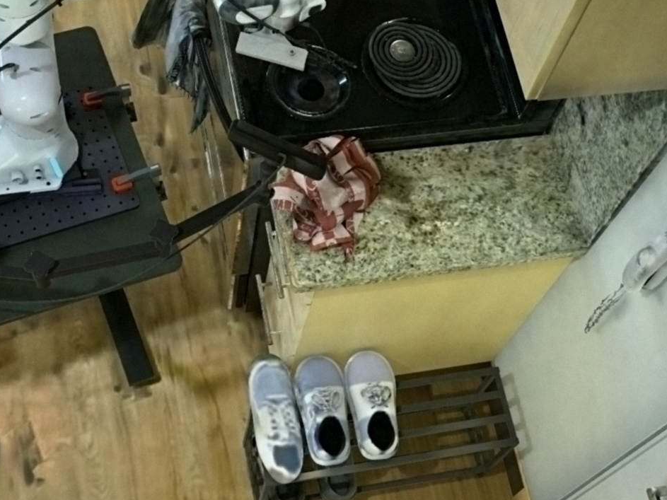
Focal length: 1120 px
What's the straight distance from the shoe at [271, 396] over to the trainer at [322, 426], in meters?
0.14
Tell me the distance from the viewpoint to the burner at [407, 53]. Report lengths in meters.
2.36
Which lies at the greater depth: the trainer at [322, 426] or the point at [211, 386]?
point at [211, 386]
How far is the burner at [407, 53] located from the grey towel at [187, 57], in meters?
0.51
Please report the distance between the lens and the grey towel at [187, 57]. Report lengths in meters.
2.53
